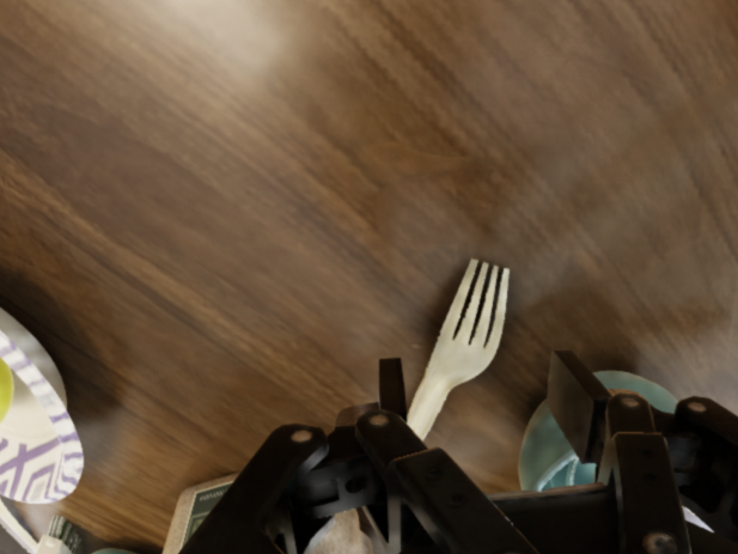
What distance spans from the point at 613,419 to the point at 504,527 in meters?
0.05

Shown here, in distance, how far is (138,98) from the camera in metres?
0.17

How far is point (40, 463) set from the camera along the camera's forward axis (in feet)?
0.78

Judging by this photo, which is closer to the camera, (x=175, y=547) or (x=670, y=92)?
(x=670, y=92)

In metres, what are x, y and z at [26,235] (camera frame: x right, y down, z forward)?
(-0.152, -0.022, 0.192)

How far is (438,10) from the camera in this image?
15.7cm

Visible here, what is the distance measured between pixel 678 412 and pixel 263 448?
0.10 metres

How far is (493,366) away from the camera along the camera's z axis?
228mm

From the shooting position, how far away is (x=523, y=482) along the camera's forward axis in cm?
20.7

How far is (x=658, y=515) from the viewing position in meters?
0.07

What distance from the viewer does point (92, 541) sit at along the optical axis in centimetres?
30.7

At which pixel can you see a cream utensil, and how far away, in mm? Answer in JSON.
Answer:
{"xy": [468, 360], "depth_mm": 207}

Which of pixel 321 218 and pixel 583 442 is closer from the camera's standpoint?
pixel 583 442

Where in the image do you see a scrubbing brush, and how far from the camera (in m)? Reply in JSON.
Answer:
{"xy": [56, 545], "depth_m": 0.271}

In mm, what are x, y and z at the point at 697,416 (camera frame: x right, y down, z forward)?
(83, 33, 106)

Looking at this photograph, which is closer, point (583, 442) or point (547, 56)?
point (583, 442)

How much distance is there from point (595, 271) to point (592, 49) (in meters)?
0.09

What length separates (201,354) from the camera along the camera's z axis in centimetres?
22.3

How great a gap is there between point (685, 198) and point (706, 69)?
56 mm
